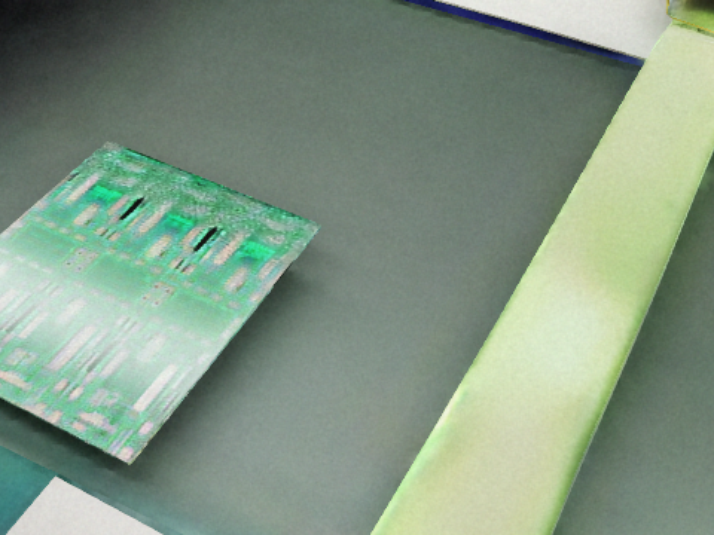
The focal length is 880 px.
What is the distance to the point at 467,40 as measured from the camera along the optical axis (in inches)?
23.35

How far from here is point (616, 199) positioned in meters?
0.423

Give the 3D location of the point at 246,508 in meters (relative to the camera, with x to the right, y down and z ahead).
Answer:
(-0.046, 0.100, 0.367)

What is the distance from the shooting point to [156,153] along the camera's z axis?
515 millimetres

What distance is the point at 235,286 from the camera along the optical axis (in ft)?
1.338

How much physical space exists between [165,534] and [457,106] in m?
0.315

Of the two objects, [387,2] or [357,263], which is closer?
[357,263]

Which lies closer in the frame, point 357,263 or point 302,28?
point 357,263

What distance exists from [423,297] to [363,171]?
9.8 cm

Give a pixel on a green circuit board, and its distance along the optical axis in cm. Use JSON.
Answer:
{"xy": [107, 241], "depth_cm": 42.6}

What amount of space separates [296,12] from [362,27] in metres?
0.048

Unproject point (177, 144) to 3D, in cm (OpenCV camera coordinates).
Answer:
(-10.4, -7.2, 52.0)

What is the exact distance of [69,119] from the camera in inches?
21.07

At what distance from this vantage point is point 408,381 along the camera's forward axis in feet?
1.342

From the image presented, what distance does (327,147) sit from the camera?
51.9cm

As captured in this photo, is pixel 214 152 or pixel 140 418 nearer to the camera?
pixel 140 418

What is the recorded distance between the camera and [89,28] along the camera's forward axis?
599 millimetres

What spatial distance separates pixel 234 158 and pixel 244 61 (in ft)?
0.310
